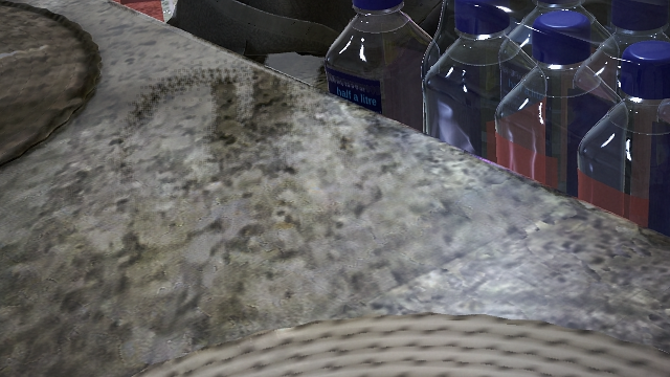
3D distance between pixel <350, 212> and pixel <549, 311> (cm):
12.9
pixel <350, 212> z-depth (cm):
61.4
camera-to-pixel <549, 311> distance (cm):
52.6
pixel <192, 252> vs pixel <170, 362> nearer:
pixel <170, 362>
